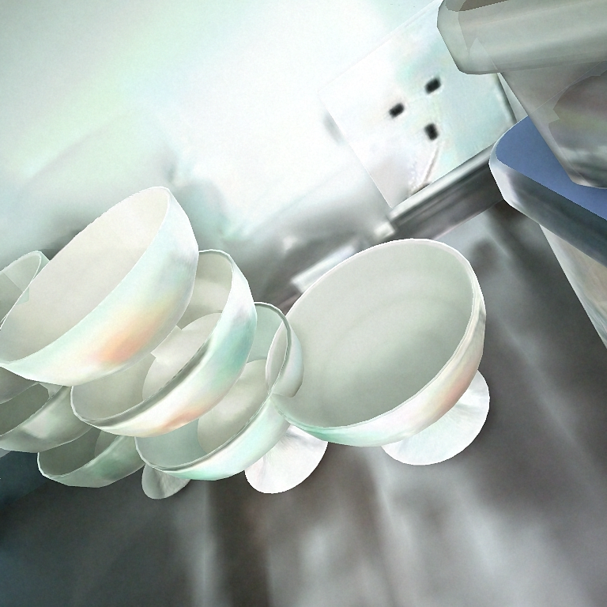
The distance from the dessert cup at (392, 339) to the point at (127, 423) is 13 cm.
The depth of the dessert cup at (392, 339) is 27 cm.
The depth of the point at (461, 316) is 25 cm.
